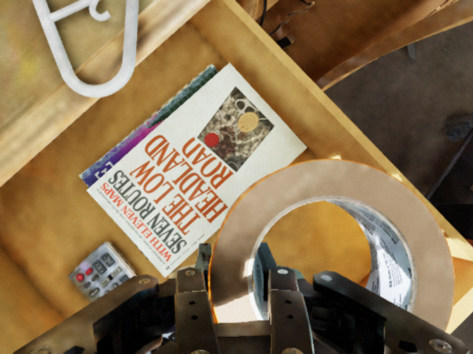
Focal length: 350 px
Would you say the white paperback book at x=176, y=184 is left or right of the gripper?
left
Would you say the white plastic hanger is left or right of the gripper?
left
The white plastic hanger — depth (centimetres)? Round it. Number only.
20
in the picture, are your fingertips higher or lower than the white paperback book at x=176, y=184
lower
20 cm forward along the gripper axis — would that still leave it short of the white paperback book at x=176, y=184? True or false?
false
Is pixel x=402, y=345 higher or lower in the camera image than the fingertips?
lower
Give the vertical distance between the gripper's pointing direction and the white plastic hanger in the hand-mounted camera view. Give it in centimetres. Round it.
up by 9
